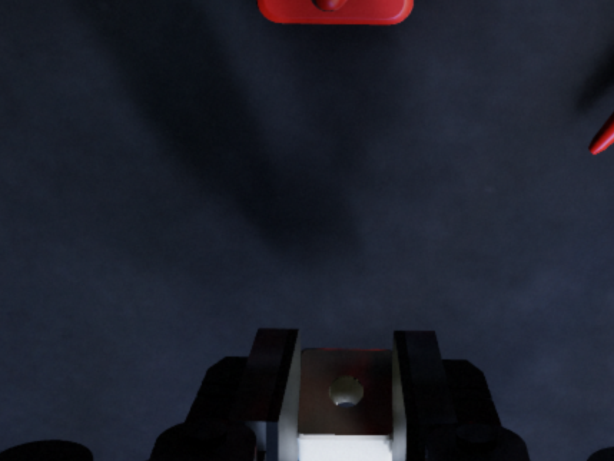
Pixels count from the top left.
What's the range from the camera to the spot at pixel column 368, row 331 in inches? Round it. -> 7
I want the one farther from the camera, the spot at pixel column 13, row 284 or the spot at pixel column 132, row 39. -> spot at pixel column 13, row 284
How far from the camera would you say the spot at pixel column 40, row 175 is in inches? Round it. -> 7
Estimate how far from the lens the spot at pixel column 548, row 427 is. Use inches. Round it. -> 8
